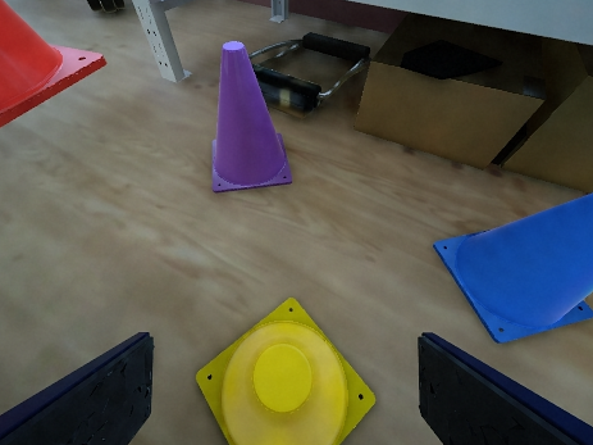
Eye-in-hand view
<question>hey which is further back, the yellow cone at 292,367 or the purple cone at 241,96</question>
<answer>The purple cone</answer>
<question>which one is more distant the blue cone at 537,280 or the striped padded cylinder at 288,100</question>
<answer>The striped padded cylinder</answer>
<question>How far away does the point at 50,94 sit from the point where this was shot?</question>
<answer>0.152 m</answer>
